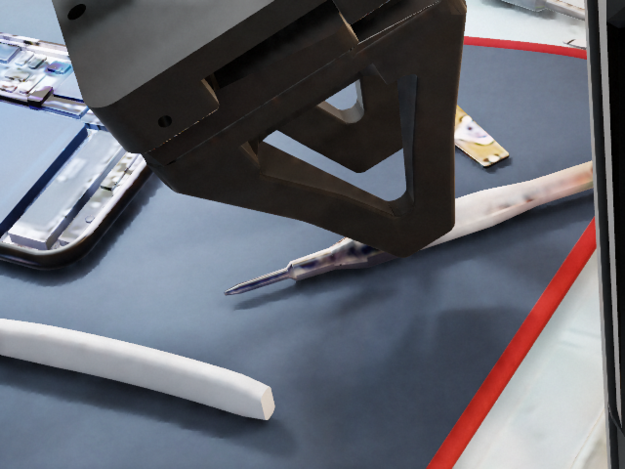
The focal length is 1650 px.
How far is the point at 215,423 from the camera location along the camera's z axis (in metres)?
0.357

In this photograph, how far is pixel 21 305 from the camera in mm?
393

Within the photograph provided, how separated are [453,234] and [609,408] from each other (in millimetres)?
281

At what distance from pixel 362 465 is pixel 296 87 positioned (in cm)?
8.5

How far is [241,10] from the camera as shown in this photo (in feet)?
0.917

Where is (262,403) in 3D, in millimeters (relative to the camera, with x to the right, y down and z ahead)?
(-11, 36, 349)

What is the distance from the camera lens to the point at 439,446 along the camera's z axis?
343mm

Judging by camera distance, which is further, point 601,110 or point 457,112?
point 457,112

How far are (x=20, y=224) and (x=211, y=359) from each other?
69 mm

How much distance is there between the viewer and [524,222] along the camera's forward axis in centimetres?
39.1

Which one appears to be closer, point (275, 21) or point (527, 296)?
point (275, 21)

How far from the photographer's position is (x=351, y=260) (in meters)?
0.382

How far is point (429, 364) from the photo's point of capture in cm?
36.1

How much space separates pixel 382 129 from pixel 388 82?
0.072 meters

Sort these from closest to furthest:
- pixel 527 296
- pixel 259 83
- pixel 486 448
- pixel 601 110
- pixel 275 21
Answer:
pixel 601 110 < pixel 275 21 < pixel 259 83 < pixel 486 448 < pixel 527 296

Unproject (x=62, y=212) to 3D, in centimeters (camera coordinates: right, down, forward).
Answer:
(-6.2, -0.5, 40.9)

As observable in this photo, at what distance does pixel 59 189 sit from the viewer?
416 mm
